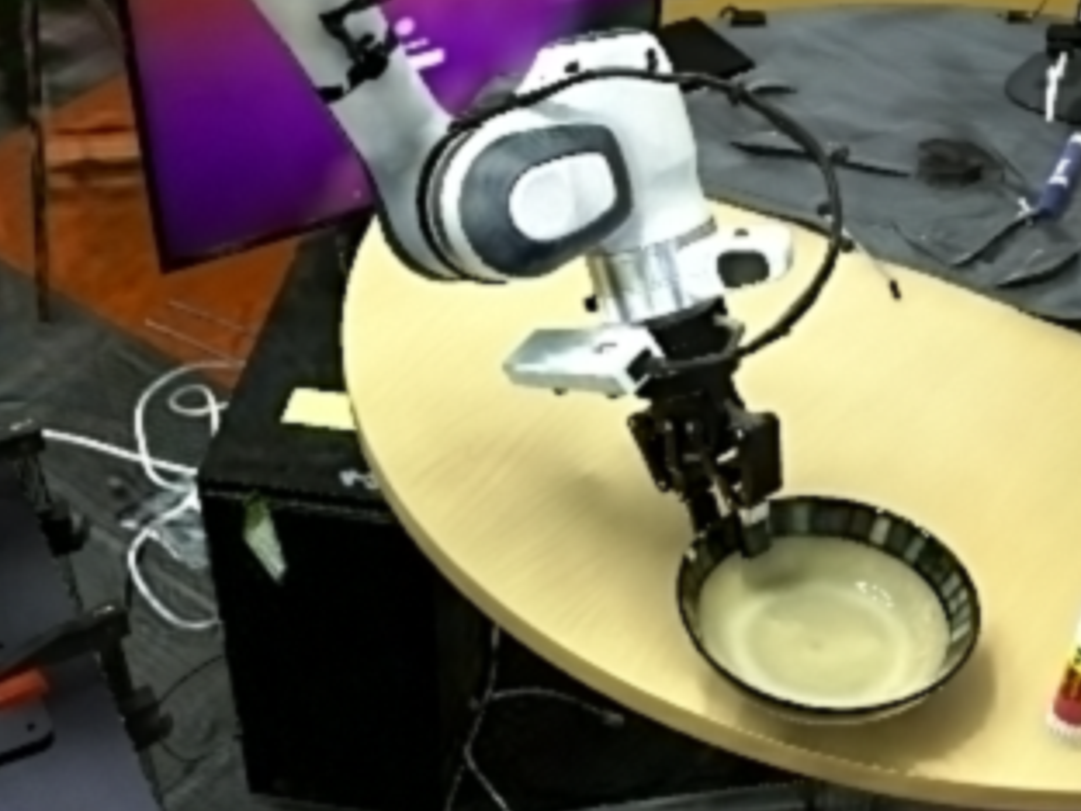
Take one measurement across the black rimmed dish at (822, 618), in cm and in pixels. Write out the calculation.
Actual size ~ 19.5 cm
Opposite edges: (679, 609), (979, 609)
Apparent size = 979 - 679 = 300 px
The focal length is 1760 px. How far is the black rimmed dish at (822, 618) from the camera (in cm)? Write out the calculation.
Depth = focal length * actual size / apparent size = 1760 * 19.5 / 300 = 114.4 cm
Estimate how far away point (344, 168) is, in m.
1.797
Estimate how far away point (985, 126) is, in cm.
165.3
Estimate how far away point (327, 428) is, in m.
1.739
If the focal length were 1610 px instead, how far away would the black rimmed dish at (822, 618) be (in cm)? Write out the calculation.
Depth = focal length * actual size / apparent size = 1610 * 19.5 / 300 = 104.7 cm
